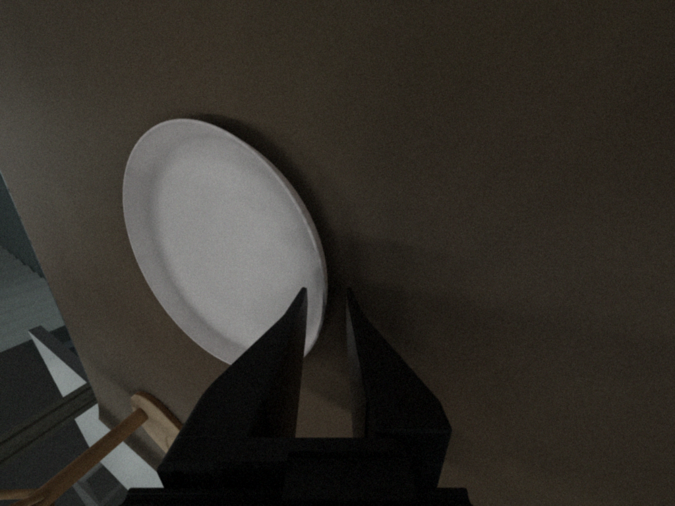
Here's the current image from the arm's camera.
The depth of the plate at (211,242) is 7 inches.
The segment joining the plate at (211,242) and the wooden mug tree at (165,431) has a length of 15 inches.
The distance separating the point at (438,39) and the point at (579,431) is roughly 8 inches.
